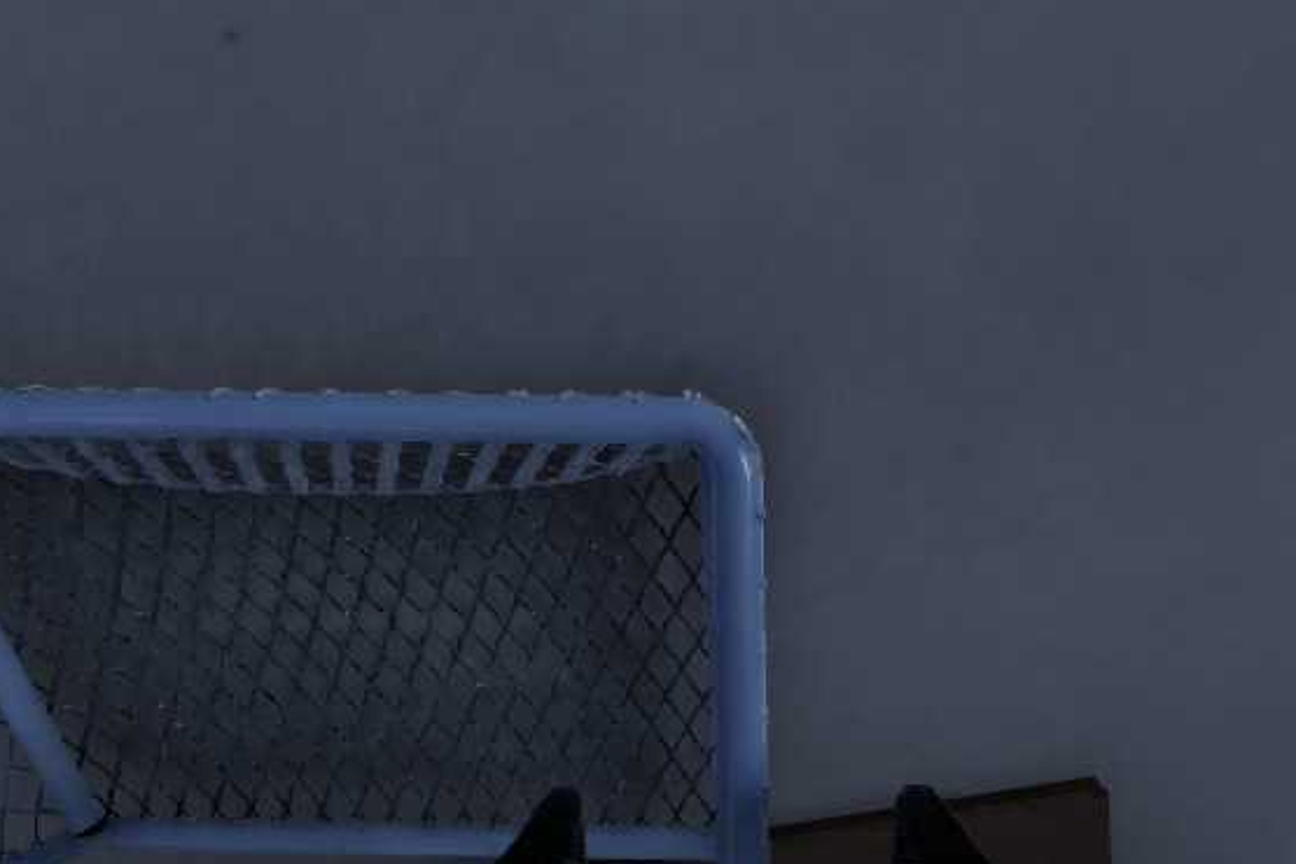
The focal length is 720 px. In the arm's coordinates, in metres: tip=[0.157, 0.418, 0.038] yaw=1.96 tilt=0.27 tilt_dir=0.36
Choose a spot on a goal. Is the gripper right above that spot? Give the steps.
Goal: at (344, 416)
Spot straight below the gripper: (744, 771)
Offset right in the picture ≈ -0.066 m
Offset up in the picture ≈ 0.048 m
Picture right, in the arm's axes = (cos(yaw), sin(yaw)) = (cos(1.96), sin(1.96)) = (-0.379, 0.925)
Picture up, in the arm's axes = (-sin(yaw), cos(yaw)) = (-0.925, -0.379)
Move = offset right × picture right + offset up × picture up = -0.066 × (-0.379, 0.925) + 0.048 × (-0.925, -0.379) = (-0.019, -0.079) m
New position = tip + move = (0.157, 0.418) + (-0.019, -0.079) = (0.138, 0.339) m
Length of the move = √((-0.019)² + (-0.079)²) = 0.081 m
Lined up (within 0.02 m)? 0.081 ≥ 0.02, so no
